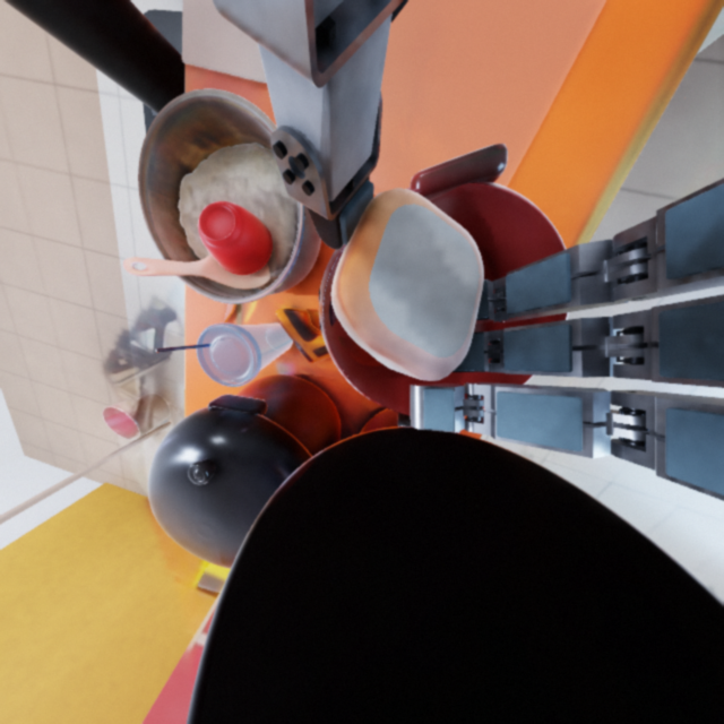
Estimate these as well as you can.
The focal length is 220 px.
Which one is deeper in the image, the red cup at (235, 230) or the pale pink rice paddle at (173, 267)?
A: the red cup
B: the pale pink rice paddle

B

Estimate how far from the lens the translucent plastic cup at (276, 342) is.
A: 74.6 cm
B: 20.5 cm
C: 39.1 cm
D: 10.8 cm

C

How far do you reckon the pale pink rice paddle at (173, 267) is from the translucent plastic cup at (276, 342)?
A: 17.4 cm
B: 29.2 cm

A

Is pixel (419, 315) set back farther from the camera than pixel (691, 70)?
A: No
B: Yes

A

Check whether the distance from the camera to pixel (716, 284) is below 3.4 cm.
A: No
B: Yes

A

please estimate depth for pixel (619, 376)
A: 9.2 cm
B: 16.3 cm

A

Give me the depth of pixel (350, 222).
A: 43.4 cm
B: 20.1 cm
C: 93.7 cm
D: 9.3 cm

D

